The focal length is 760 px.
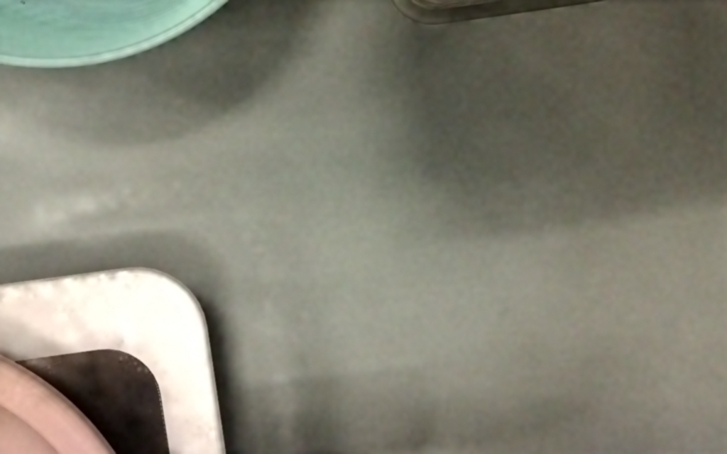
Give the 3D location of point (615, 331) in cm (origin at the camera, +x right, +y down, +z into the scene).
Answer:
(8.1, 3.4, 24.5)

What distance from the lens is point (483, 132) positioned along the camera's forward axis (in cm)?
23.8

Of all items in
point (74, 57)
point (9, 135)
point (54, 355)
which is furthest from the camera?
point (9, 135)

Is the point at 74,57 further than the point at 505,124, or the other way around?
the point at 505,124

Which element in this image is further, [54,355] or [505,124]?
[505,124]

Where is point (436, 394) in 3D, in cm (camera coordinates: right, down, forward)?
(2.3, 5.3, 24.3)

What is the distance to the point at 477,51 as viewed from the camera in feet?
0.774

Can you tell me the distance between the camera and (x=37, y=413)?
18.4cm

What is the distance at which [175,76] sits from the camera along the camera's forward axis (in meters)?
0.231

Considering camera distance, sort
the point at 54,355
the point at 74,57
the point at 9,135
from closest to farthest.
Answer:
the point at 74,57 < the point at 54,355 < the point at 9,135

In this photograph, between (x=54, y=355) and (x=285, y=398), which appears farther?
(x=285, y=398)

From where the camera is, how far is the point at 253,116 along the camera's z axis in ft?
0.766

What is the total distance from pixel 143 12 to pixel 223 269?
8.0cm

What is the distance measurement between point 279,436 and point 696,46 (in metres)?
0.180

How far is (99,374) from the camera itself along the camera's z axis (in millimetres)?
203

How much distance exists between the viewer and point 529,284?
0.242 m

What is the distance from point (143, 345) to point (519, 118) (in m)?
0.130

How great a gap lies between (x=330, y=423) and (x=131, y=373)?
0.068m

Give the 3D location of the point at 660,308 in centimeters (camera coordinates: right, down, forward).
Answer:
(9.5, 2.6, 24.5)

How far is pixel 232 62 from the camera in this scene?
23.2 centimetres

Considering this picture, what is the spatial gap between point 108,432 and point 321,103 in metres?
0.112

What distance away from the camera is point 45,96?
23.0cm

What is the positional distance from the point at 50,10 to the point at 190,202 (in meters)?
0.068
